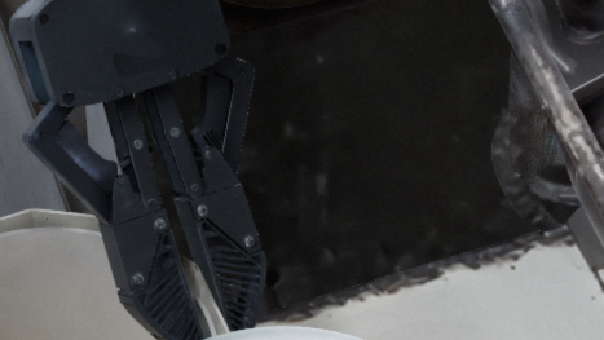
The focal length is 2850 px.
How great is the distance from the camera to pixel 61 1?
1184 millimetres

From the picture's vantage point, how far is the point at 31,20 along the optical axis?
3.896ft

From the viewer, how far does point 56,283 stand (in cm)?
128.7

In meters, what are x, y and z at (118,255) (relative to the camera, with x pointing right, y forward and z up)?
(-0.078, 1.213, -0.036)

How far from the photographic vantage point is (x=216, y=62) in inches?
48.20

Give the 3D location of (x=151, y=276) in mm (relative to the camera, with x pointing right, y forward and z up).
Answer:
(-64, 1213, -45)

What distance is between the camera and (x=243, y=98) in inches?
48.37

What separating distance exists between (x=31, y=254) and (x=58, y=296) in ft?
0.11

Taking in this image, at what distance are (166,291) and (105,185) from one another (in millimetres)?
52

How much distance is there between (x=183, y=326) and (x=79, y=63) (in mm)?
124

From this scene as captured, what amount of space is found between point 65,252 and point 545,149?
0.27m

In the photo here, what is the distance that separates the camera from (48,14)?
3.878 feet

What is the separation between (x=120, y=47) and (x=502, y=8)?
18.7cm

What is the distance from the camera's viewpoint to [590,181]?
47.94 inches

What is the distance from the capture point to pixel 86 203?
1216 millimetres

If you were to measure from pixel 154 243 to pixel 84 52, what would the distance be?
0.09 meters

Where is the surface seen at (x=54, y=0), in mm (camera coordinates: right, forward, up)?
(-102, 1183, 70)

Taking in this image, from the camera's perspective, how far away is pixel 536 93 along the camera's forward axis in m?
1.26
